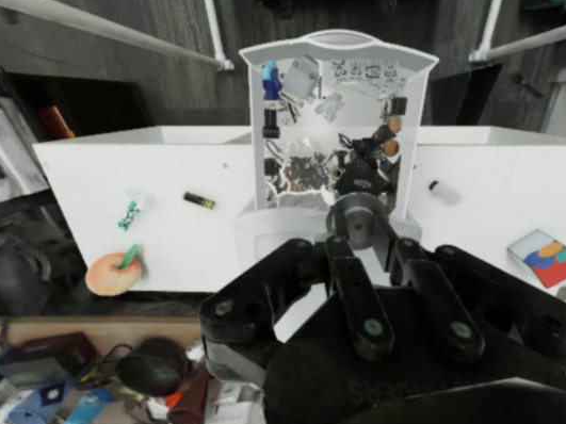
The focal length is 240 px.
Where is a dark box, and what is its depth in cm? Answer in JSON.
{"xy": [33, 369], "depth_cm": 61.3}
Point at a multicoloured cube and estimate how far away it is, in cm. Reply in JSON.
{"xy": [545, 262], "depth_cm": 37.1}
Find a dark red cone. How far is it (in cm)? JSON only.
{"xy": [186, 408], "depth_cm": 55.3}
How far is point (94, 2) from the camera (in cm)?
100.9
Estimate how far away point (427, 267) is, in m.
0.096
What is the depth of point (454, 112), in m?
0.907
